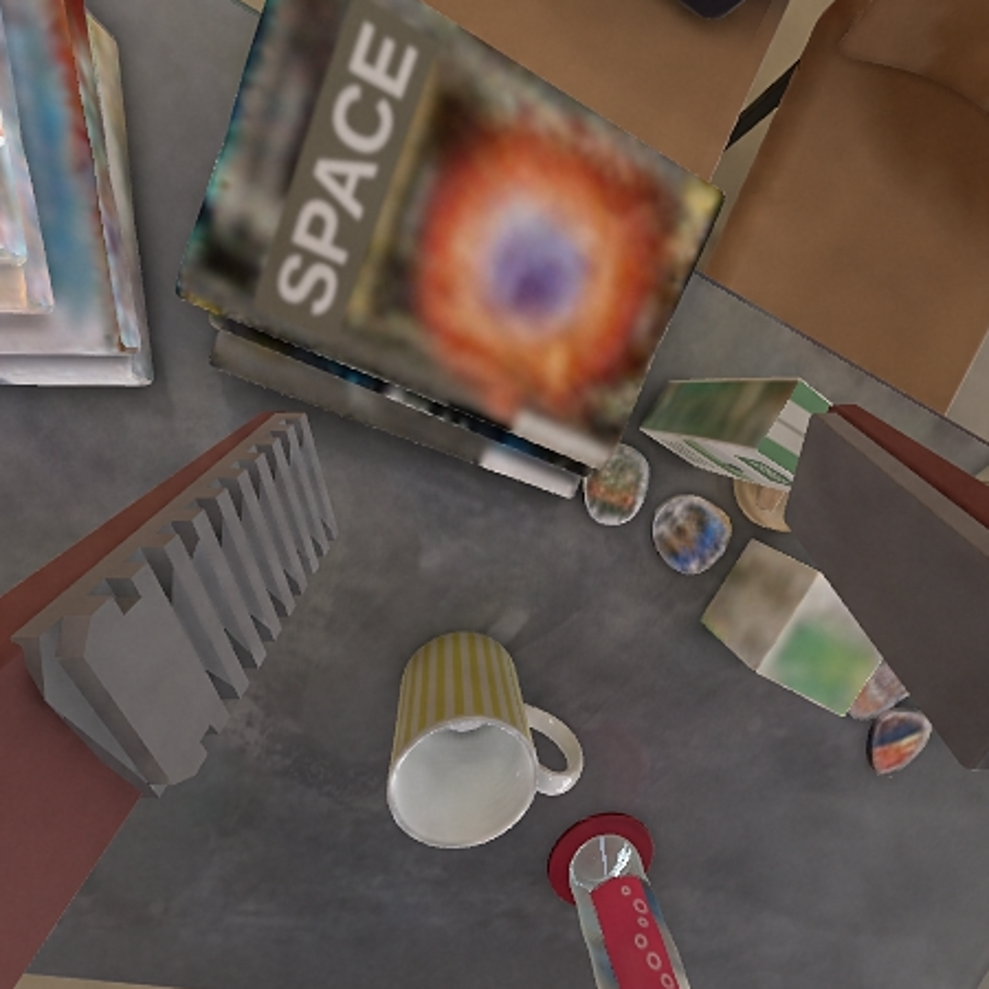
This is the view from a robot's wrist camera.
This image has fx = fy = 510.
- The green white box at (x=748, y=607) is how far from the camera? Tell me briefly.
- About 34.7 centimeters from the camera.
- the move, not forward, that aims the claw at the mug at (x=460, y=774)? Answer in a sentence.
- 5.7 centimeters to the left and 28.0 centimeters down should do it.
- Alignment to the green white box, two components please: lateral and vertical. Tell me briefly.
- Correction is 13.6 centimeters to the right and 21.1 centimeters down.
- How far back from the lens is the mug? Tell me briefly.
- Around 31.8 centimeters.
- What's the planar correction from the current tool axis to the point at (x=308, y=31)? Tell me briefly.
- Just 10.5 centimeters to the left and 9.5 centimeters up.
- Would the hand remain short of the white green milk carton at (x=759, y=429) following a 7 centimeters forward move along its axis?
- yes
- How far do I shift left or right to line up with the white green milk carton? Tell me briefly.
- My estimate is 9.3 centimeters to the right.
- In the image from the wrist camera, what shift lines the gripper up on the point at (x=484, y=80)? Tell me briefly.
- It needs 3.0 centimeters to the left and 8.0 centimeters up.
